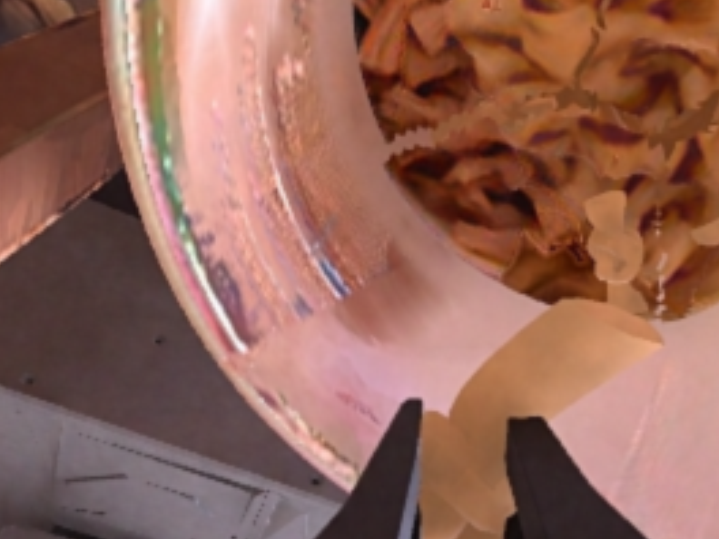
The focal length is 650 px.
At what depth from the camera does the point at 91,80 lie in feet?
0.637

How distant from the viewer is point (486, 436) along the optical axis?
94 millimetres

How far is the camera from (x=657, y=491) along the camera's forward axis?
0.767 feet

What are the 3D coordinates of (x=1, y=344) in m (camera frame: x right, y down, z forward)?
(-0.201, 0.046, 0.406)

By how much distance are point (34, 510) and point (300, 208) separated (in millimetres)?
344

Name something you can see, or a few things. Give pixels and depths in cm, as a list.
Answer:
- loose tan knot (540, 355): 8.5 cm

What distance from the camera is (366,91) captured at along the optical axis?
1.024ft

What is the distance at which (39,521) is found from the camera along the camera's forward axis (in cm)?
45.8

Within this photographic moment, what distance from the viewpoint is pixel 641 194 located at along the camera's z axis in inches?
11.76

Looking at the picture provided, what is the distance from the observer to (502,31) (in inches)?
10.66

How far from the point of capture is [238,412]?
1.374 feet

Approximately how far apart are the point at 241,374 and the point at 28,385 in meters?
0.259

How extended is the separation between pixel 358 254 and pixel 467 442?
0.559 feet

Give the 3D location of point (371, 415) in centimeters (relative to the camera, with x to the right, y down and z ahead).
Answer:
(0.6, 5.1, 22.1)
